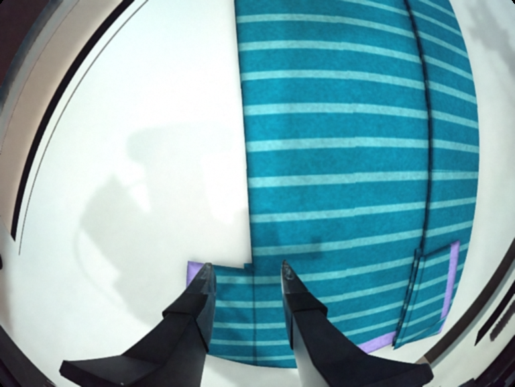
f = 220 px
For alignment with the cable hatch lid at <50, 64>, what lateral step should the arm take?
Left 8.7 inches.
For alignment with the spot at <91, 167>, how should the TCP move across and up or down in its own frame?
Left 5.6 inches, up 1.3 inches.
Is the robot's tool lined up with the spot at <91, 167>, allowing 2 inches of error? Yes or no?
No.
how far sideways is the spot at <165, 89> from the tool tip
Left 2.5 inches.
